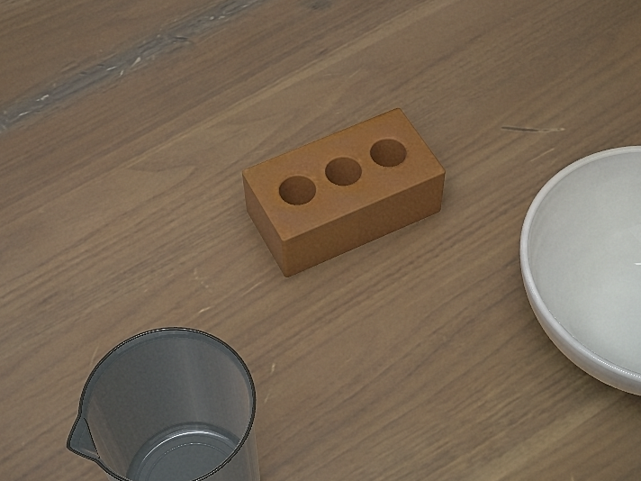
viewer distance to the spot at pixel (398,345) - 23.3 inches.
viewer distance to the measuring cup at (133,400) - 20.5 inches.
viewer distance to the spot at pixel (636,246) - 23.9 inches.
